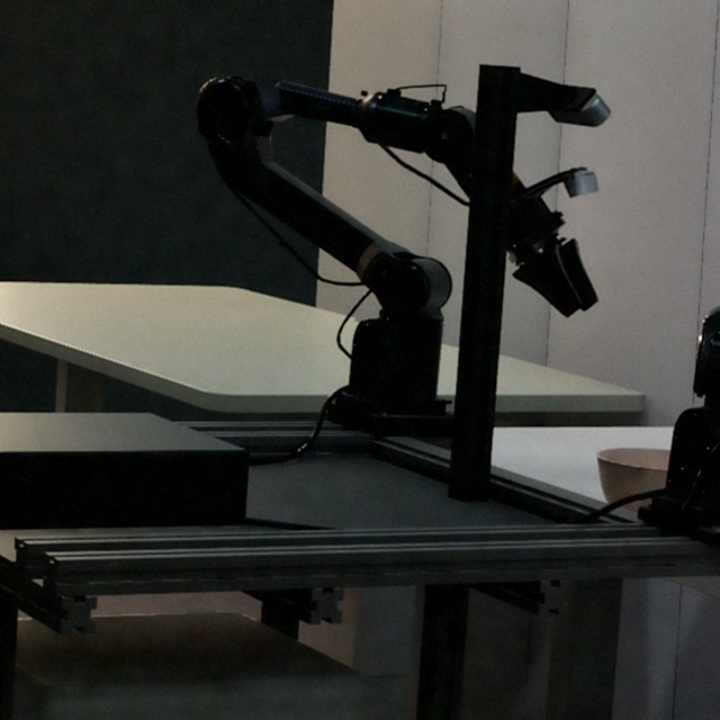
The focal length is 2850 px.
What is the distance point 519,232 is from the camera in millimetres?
3043

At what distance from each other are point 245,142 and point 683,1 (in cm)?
107.6

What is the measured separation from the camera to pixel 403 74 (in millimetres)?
4740

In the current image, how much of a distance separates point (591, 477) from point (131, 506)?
0.85 m

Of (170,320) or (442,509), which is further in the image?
(170,320)

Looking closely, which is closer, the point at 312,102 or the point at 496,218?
the point at 496,218

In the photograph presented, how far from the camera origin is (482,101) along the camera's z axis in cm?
277.0

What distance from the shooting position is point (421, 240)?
15.357 ft

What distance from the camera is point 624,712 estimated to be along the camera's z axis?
4.12 meters

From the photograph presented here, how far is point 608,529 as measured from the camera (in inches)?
100.67

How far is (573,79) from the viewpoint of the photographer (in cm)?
425.0

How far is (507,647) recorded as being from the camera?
4421 mm

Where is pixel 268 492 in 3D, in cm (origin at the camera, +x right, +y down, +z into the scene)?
(-9.0, 12.9, 278.0)

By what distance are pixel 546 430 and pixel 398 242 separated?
119.3cm

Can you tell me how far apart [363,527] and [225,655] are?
7.14 inches

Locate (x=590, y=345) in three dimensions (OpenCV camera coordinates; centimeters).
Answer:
(34.0, -2.1, 420.5)

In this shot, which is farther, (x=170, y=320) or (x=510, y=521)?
(x=170, y=320)
